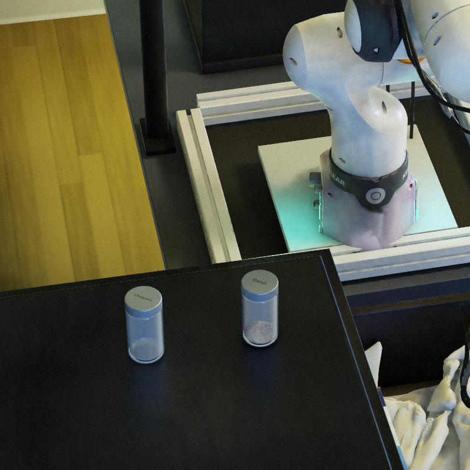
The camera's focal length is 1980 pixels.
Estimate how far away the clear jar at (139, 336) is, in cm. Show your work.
Physical size ≈ 4.4 cm
Endpoints: (126, 337), (163, 335)
Apparent size = √((163 - 126)² + (337 - 335)²) = 37 px
Distance from the camera = focal length × physical size / apparent size = 1980 × 4.4 / 37 = 235.5 cm
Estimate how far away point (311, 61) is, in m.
2.741
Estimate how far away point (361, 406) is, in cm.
233.2
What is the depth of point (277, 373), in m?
2.375
